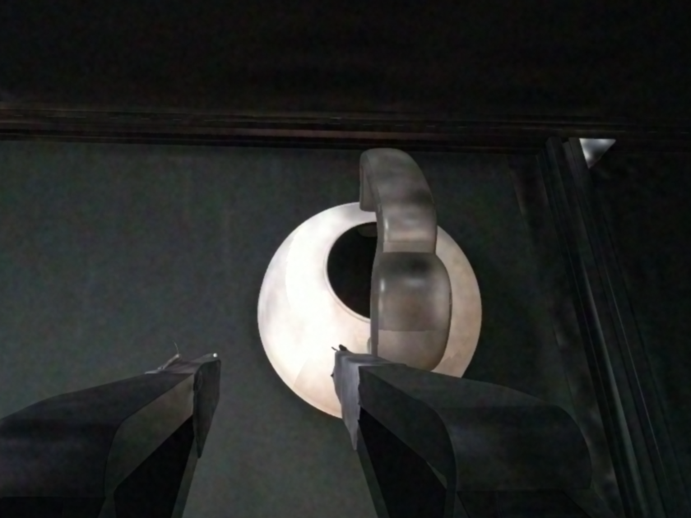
fingers to the surface at [130, 276] how far
a) 7.3 in
b) 14.0 in
c) 27.0 in
a)

How far should I advance the hand so its fingertips are level with the surface at [393, 337]?
a) 2.3 in
b) 1.1 in
b)

Under 5 in from my fingertips to the surface at [87, 321]?
a) Yes
b) No
b)

